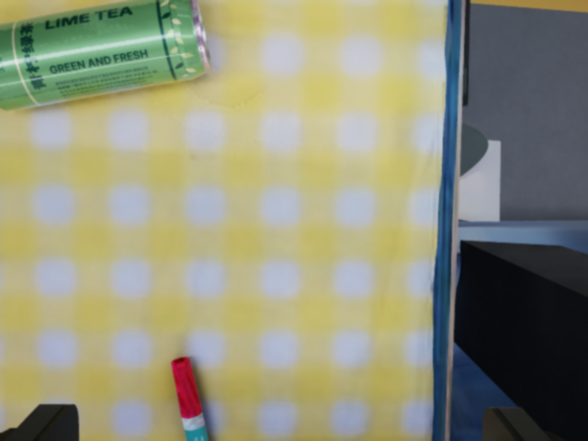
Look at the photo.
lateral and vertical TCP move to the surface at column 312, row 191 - 2.2 centimetres right, then 3.1 centimetres up
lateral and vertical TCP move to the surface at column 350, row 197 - 5.0 centimetres right, then 2.6 centimetres up
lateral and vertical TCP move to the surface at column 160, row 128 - 8.9 centimetres left, then 7.7 centimetres up
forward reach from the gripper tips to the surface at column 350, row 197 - 34.6 centimetres
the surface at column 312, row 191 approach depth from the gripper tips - 34.6 centimetres
